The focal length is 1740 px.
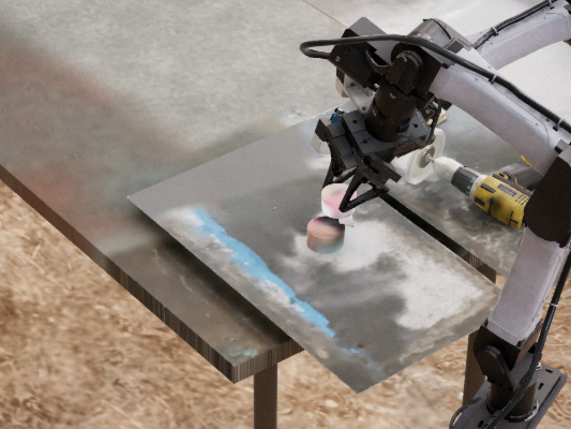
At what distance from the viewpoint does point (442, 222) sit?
108.14 inches

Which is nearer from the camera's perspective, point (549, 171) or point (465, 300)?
point (549, 171)

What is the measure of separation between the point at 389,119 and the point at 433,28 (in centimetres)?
14.0

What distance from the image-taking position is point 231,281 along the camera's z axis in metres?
2.626

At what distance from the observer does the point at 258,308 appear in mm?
2576

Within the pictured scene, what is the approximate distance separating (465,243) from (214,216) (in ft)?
1.300

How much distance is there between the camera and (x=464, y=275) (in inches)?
104.04

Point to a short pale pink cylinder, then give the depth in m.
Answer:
[334,200], 2.641 m

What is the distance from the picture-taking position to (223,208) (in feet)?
9.092

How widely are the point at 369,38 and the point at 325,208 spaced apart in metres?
0.592

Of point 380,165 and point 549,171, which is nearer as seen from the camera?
point 549,171

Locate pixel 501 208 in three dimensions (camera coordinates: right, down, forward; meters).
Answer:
(0.336, -0.009, 2.714)

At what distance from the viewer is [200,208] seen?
277.1cm

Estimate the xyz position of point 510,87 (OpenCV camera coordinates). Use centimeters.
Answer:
(27.2, -15.3, 210.8)

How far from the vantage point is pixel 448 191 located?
2.813 meters

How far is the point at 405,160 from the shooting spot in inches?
113.42

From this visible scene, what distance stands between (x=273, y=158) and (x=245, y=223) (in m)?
0.183

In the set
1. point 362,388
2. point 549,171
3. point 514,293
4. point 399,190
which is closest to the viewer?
point 549,171

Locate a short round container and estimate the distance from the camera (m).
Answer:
[319, 235], 2.674 m
